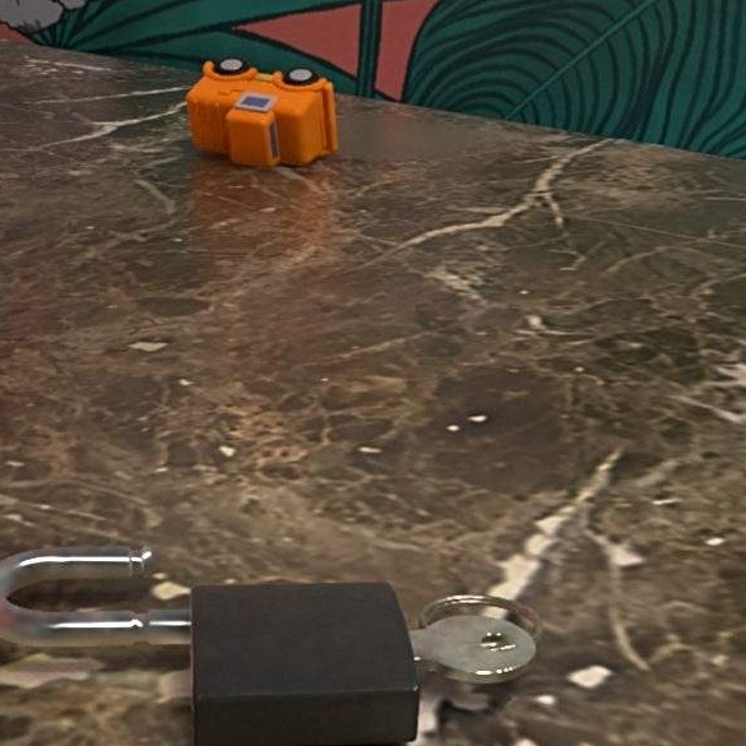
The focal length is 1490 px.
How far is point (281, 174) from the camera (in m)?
0.492
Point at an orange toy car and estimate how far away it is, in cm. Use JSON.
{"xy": [300, 133], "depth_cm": 49.2}
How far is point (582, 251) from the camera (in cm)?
43.2
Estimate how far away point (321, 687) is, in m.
0.187
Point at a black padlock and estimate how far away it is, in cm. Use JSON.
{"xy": [343, 691], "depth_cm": 18.8}
